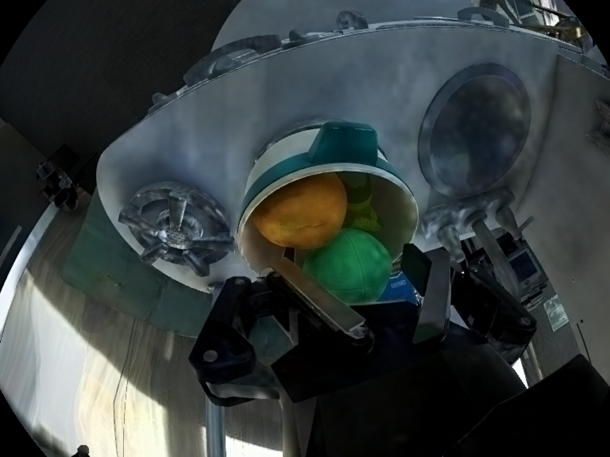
Query: how much distance between gripper fingers and point (492, 184)
(in cm)
Result: 23.1cm
Query: How far are the tips of the gripper jaws from the sink basin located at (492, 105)? (in cm)
Result: 26.1cm
Query: Looking at the gripper, is point (194, 194) off to its left or its right?
Result: left
Query: tcp to point (244, 128) along the approach axis, how far
(in cm)
Result: 3.7cm
Query: How far must I translate sideways so my jaws align with point (244, 128)? (in cm)
Result: left by 8.2cm
Query: Tool tip moves 3cm along its heading. Still short of point (194, 194) afterwards? True or false?
Result: true
